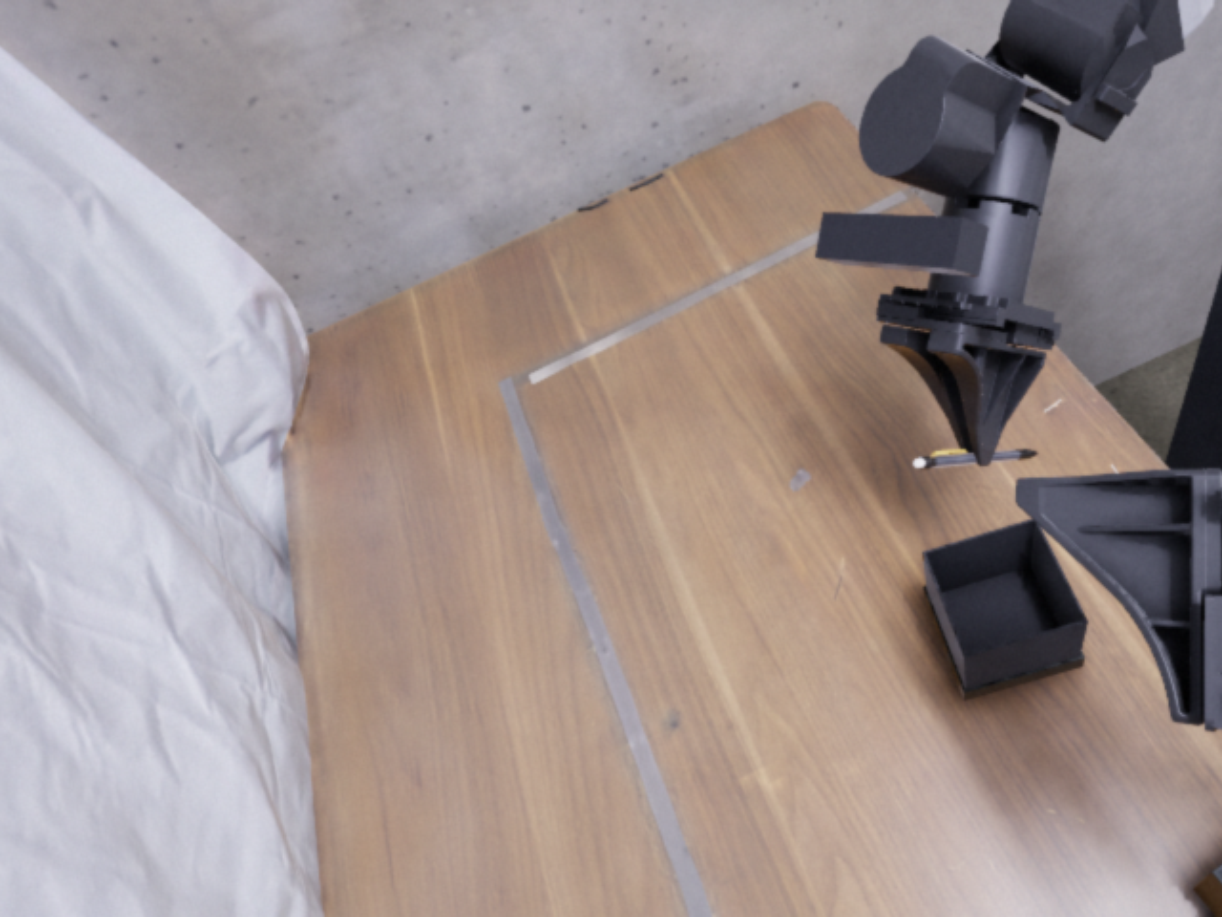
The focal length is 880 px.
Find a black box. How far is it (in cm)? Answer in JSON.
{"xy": [1028, 621], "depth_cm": 65.2}
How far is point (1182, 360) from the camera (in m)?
1.77
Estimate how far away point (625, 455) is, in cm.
84.0
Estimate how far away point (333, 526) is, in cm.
87.8
